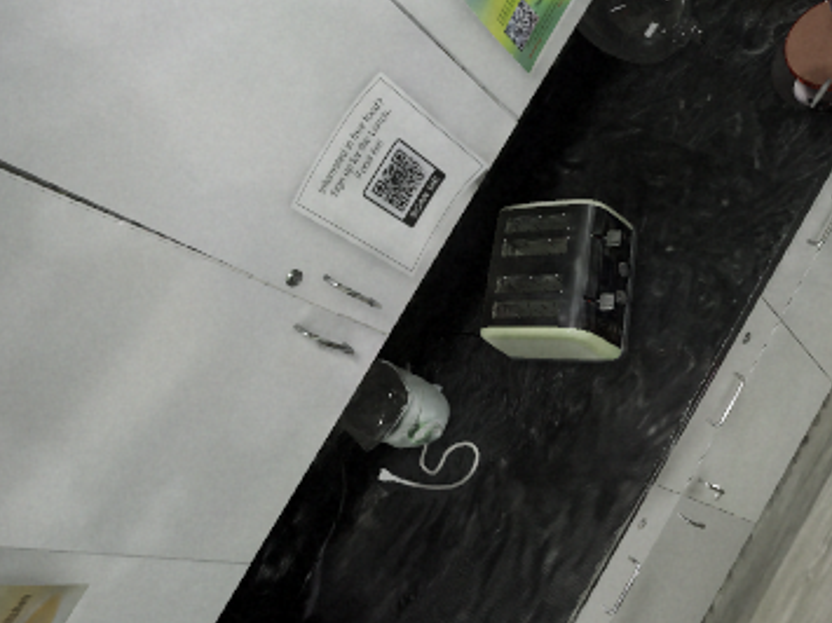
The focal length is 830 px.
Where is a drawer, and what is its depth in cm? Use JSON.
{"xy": [772, 293], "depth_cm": 156.1}
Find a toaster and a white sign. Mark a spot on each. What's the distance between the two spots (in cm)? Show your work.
Toaster: at (535, 312), depth: about 158.3 cm
White sign: at (404, 200), depth: about 119.3 cm
Gap in the image plane: about 29.8 cm
Depth gap = 158.3 - 119.3 = 39.0 cm
Distance = sqrt(gap in the image plane^2 + depth gap^2) = sqrt(29.8^2 + 39.0^2) = 49.1 cm
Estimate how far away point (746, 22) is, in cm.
170.2
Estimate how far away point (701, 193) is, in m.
1.605
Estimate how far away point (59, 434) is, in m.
0.951
